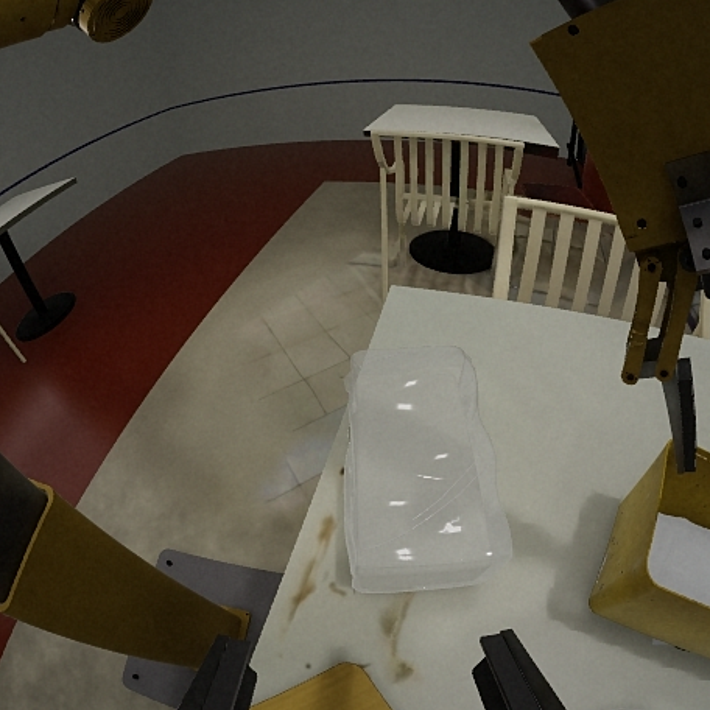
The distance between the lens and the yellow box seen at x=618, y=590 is 19.8 cm.
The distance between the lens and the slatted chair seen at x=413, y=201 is 138.6 cm.
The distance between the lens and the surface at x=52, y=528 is 31.2 cm.
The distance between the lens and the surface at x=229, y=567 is 92.8 cm.
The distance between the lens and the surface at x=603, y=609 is 21.8 cm.
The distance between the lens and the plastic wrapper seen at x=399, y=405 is 29.9 cm.
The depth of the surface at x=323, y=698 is 20.9 cm.
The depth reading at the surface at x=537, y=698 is 7.3 cm.
